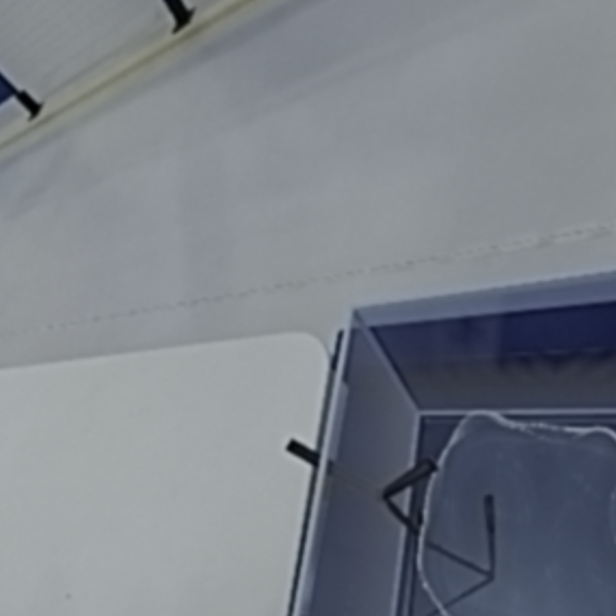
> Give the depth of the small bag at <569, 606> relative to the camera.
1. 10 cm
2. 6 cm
2
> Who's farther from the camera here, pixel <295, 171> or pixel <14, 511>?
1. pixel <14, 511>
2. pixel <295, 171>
2
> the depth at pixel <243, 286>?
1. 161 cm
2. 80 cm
1
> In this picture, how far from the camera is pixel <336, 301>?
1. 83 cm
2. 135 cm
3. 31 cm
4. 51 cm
2
